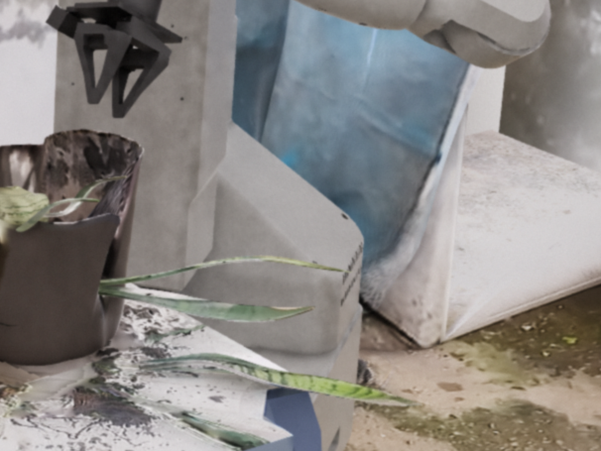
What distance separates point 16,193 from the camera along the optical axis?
236.4 centimetres

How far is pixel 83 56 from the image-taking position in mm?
2844

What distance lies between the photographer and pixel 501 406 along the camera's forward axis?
4034 mm

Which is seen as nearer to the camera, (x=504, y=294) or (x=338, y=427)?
(x=338, y=427)

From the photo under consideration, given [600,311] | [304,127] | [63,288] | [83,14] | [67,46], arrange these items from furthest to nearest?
[600,311]
[304,127]
[67,46]
[83,14]
[63,288]

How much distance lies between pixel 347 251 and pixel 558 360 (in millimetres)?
737

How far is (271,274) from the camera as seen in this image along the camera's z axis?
3.488 m

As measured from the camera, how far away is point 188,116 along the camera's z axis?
10.678 feet

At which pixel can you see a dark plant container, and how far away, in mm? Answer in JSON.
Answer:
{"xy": [42, 253], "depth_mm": 2534}

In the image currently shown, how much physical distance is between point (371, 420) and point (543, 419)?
0.868 ft

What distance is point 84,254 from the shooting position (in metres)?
2.562

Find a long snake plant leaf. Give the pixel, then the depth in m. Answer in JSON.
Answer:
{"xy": [191, 359], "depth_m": 2.598}

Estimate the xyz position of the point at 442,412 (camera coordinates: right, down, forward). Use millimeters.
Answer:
(208, 274, 3988)

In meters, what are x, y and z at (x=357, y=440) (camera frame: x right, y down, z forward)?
(0.081, 0.306, 3.878)

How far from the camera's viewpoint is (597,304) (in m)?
4.403

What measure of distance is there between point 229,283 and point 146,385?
92.8cm

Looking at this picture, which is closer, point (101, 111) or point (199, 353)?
point (199, 353)

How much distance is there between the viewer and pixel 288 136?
3940 mm

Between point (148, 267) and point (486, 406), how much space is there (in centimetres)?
86.0
